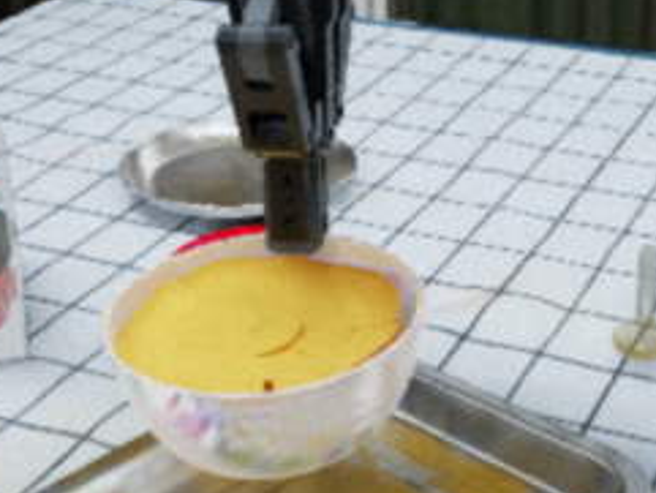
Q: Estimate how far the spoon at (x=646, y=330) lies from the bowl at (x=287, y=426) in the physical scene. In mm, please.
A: 258
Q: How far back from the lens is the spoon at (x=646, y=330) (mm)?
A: 673
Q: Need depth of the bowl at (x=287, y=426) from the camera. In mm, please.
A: 476
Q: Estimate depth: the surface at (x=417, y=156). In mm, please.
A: 877
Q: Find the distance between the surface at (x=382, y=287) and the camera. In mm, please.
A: 540
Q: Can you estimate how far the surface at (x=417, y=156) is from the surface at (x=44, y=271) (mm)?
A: 246
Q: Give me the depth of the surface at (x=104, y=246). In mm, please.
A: 779
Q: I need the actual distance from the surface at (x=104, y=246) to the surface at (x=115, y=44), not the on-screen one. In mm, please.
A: 343
